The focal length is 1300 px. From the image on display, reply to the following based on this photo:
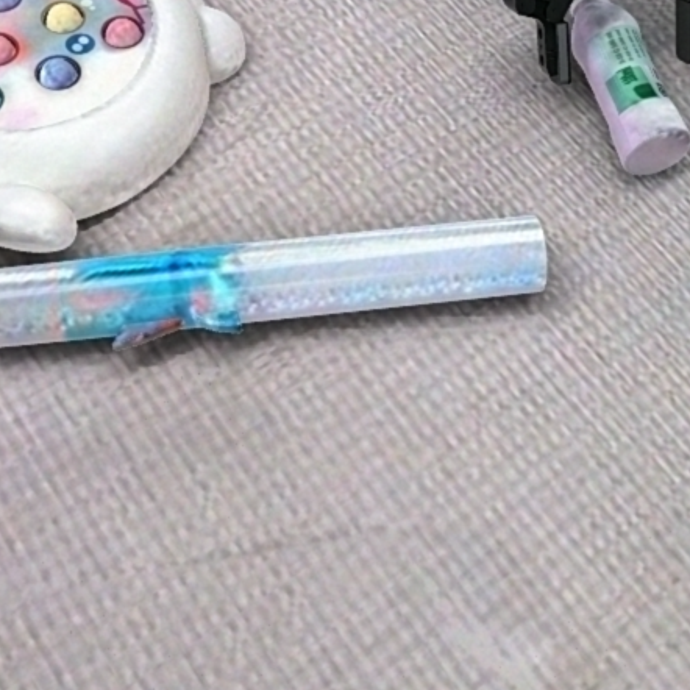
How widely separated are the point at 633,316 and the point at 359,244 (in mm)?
161

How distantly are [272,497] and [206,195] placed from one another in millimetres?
190

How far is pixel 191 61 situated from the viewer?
2.477ft

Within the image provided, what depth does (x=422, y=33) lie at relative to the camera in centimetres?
81.4

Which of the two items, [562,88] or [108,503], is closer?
[108,503]

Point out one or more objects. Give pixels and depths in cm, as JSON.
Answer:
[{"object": "clear tube", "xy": [258, 280], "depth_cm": 68.0}, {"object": "white toy", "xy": [16, 60], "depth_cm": 73.4}]

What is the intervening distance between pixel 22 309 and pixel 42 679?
18.3cm

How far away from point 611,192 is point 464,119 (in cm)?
10.0

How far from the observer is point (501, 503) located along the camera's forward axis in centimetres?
66.8

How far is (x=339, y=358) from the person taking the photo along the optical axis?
705 mm

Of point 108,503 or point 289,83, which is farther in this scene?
point 289,83

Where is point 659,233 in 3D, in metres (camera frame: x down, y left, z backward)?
(-0.065, -0.183, -0.748)

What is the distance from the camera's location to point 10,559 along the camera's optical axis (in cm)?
64.9

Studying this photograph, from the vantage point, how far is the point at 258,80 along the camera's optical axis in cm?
79.3

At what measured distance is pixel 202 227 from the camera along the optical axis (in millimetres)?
742

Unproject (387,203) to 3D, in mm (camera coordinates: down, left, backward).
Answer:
(-82, -25, -753)

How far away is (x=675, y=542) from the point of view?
660 mm
